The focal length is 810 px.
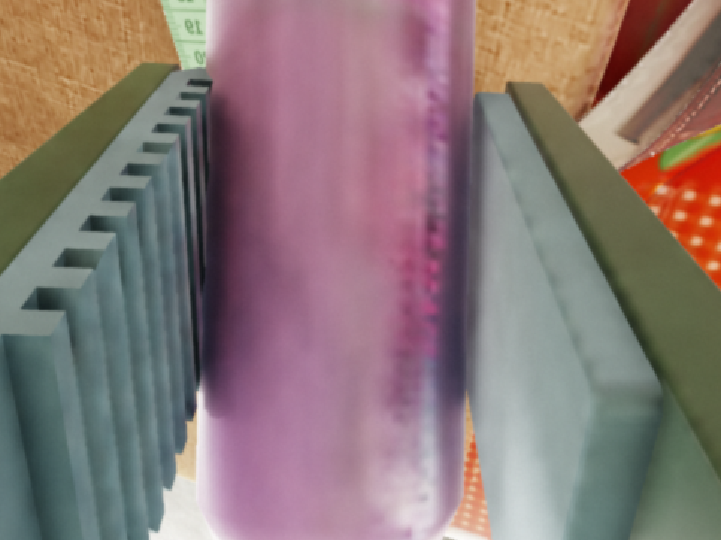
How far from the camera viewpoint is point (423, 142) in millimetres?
66

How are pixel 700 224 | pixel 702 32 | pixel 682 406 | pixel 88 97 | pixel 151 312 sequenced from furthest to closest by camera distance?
pixel 88 97
pixel 700 224
pixel 702 32
pixel 151 312
pixel 682 406

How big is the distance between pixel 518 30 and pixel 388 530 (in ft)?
0.53

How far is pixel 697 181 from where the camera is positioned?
0.753ft

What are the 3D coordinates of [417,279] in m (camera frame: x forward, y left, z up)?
(0.065, -0.005, -0.001)

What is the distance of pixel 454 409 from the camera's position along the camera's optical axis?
0.223 ft

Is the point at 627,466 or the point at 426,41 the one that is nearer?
the point at 627,466

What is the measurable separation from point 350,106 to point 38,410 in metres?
0.04

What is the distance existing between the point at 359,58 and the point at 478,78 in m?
0.16

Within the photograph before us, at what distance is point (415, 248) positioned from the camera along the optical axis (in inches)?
2.55

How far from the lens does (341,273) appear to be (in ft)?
0.21

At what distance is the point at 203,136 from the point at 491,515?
0.04 m

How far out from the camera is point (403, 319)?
64 mm

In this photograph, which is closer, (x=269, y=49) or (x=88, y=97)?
(x=269, y=49)

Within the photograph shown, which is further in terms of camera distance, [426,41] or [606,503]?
[426,41]

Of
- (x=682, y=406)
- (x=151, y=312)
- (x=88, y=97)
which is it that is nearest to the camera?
(x=682, y=406)

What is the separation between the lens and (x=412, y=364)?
0.210ft

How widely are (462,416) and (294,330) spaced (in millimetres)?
17

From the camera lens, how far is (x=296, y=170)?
0.06 metres

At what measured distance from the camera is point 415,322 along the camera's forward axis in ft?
0.21

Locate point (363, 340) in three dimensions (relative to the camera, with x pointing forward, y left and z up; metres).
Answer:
(0.063, 0.000, -0.005)

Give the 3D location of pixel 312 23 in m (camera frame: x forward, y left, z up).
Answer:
(0.064, 0.004, 0.019)
